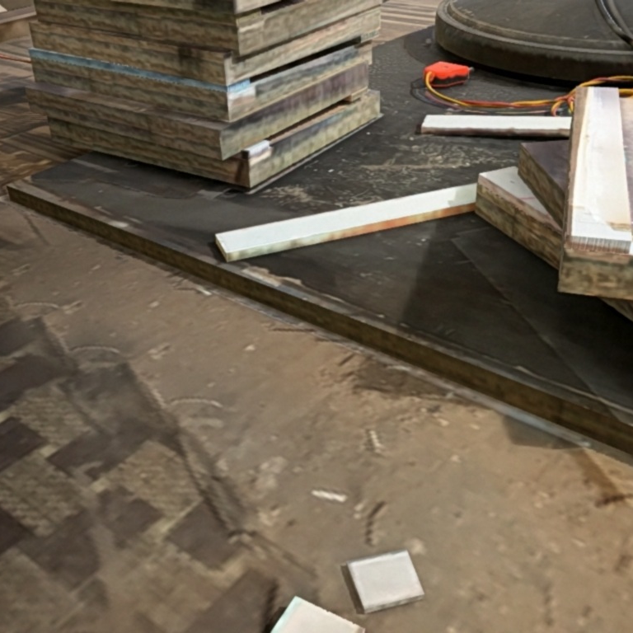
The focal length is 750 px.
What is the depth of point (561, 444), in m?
0.329
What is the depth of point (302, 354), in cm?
39.2
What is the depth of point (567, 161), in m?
0.434
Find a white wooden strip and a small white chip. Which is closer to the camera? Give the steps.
White wooden strip: at (403, 207), depth ≈ 48.9 cm
Small white chip: at (400, 583), depth ≈ 26.7 cm
Comparison: 26.7 < 48.9
Closer: small white chip
